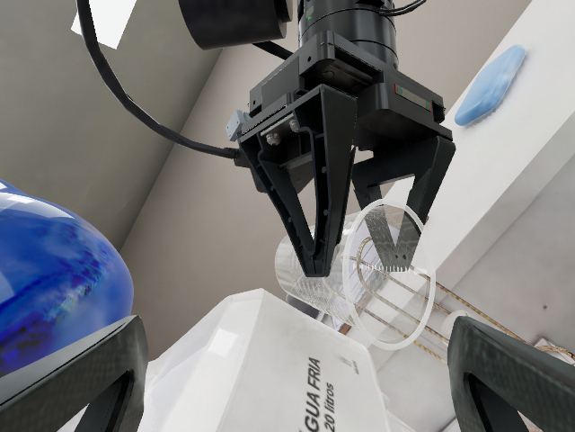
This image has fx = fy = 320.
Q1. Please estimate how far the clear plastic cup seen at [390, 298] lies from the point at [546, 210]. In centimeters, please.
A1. My estimate is 31 centimeters.

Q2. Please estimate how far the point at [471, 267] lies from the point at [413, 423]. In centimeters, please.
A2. My estimate is 25 centimeters.

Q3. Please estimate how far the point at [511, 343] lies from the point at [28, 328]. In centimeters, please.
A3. My estimate is 19 centimeters.

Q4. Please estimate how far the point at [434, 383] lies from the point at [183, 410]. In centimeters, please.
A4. My estimate is 42 centimeters.

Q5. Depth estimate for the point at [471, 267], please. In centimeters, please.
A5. Estimated at 40 centimeters.

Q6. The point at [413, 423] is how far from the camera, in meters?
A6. Estimated at 0.46 meters.

